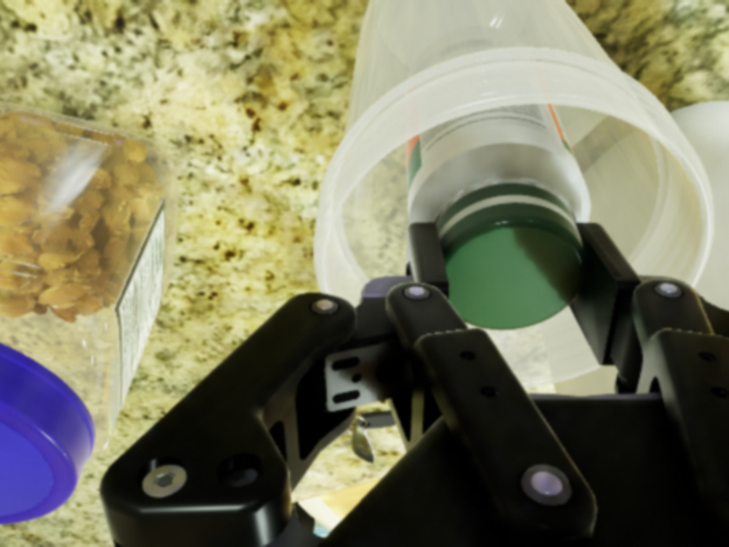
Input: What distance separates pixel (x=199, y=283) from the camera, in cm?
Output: That's 42.5cm.
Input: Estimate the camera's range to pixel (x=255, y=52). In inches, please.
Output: 12.5in from the camera.
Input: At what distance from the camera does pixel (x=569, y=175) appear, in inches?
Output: Roughly 6.4in from the viewpoint.
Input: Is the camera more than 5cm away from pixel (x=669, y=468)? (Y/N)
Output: Y
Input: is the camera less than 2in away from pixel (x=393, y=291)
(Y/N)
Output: N
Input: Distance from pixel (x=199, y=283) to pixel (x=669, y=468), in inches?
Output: Best guess: 14.7in.
